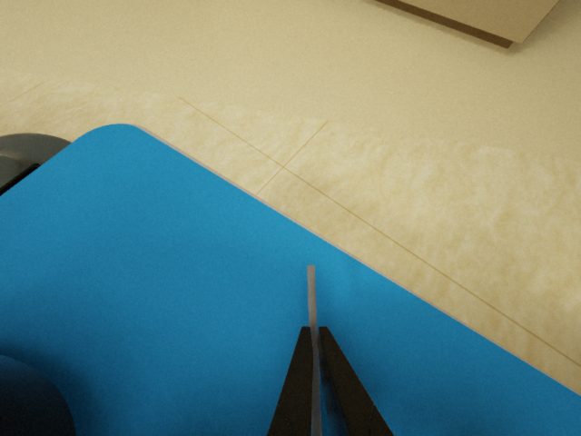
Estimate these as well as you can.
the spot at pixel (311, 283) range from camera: 11cm
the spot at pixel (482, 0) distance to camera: 63cm
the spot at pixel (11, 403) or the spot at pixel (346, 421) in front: the spot at pixel (346, 421)
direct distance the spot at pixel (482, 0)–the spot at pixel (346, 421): 107cm
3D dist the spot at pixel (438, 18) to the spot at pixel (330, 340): 114cm
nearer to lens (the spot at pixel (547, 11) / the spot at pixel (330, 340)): the spot at pixel (330, 340)
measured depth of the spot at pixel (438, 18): 76cm
